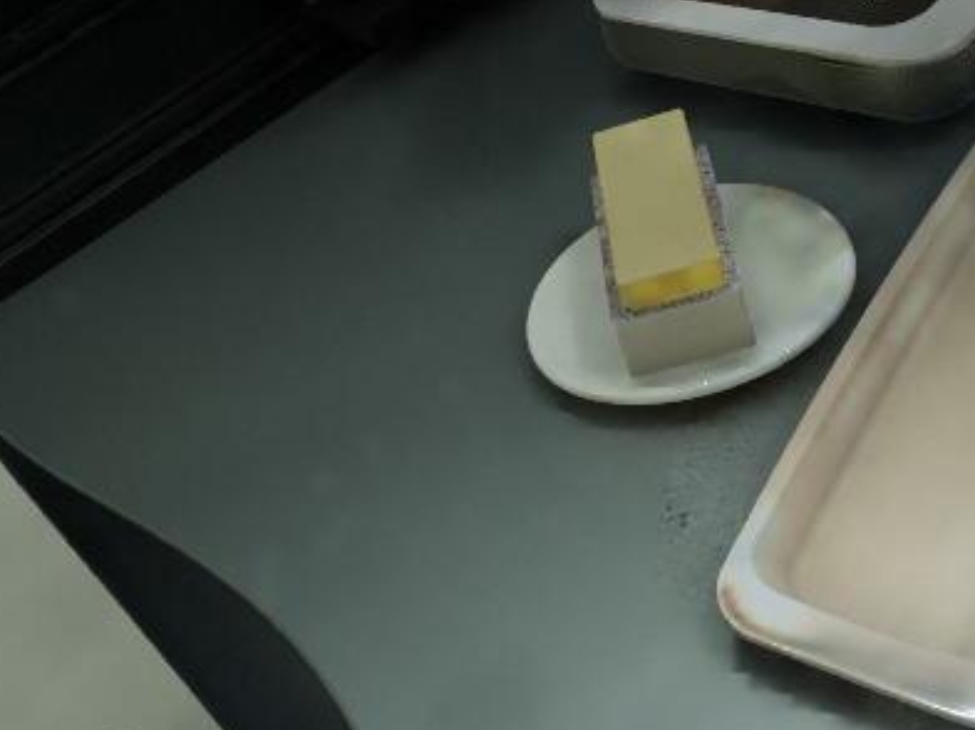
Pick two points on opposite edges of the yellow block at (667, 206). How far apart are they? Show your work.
Actual span ≈ 2.9 cm
Edge pixels: (605, 222), (704, 198)
Span in pixels = √((704 - 605)² + (222 - 198)²) = 102 px
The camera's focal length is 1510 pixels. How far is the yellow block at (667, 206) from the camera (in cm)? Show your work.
Depth = focal length · actual span / span in pixels = 1510 · 2.9 / 102 = 42.9 cm
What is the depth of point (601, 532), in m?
0.40
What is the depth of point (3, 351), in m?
0.57
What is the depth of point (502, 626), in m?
0.39
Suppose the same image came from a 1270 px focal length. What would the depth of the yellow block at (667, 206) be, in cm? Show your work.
Depth = focal length · actual span / span in pixels = 1270 · 2.9 / 102 = 36.1 cm
